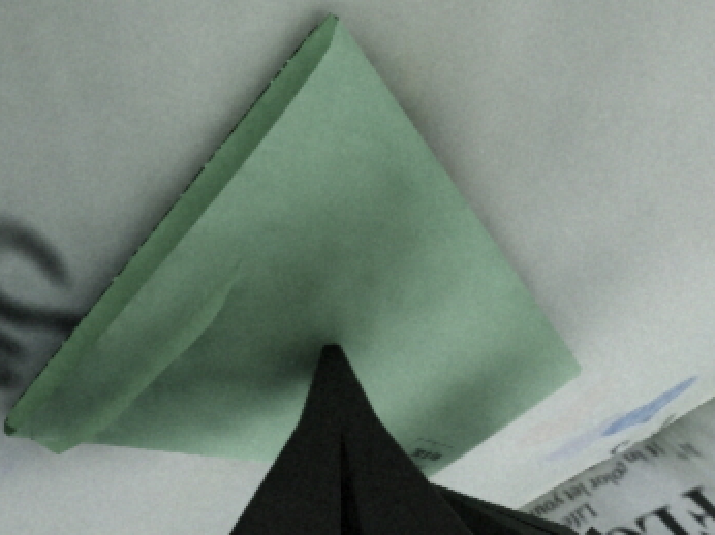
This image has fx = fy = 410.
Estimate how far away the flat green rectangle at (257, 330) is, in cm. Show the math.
Actual size: about 10.6 cm
Opposite edges: (95, 443), (458, 192)
Apparent size = sqrt((458 - 95)^2 + (443 - 192)^2) = 441 px
Distance from the camera = focal length * actual size / apparent size = 410 * 10.6 / 441 = 9.9 cm
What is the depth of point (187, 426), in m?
0.114
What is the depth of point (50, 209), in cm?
7.0
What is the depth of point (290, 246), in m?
0.082
